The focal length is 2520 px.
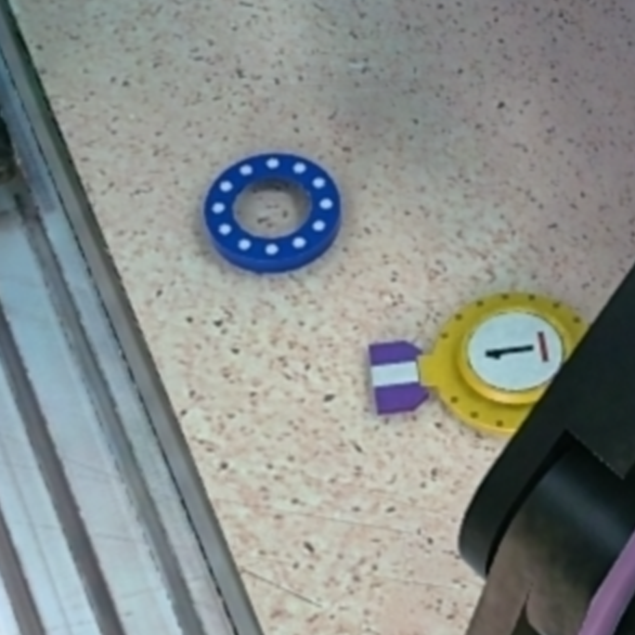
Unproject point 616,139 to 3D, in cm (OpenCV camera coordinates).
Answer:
(13.6, -8.1, 114.8)

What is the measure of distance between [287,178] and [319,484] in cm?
15.6

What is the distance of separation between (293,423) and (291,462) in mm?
19

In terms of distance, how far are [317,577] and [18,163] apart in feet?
0.879

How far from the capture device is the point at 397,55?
1.185m

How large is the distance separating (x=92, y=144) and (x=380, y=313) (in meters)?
0.165

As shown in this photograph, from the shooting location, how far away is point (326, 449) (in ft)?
3.488

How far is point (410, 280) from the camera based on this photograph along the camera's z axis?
111.0 centimetres

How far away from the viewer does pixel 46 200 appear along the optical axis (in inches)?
45.25

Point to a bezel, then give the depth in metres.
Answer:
[245,243], 1.115 metres

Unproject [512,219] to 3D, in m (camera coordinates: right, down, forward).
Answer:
(0.087, -0.044, 1.126)

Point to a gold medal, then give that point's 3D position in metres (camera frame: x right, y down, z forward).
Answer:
[412,386], at (0.041, 0.029, 1.072)

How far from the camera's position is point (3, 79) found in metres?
1.192

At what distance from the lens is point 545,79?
117.1cm

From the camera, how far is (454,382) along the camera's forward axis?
1.072m

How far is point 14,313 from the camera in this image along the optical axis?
111.5 cm

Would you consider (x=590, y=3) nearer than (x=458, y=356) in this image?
No
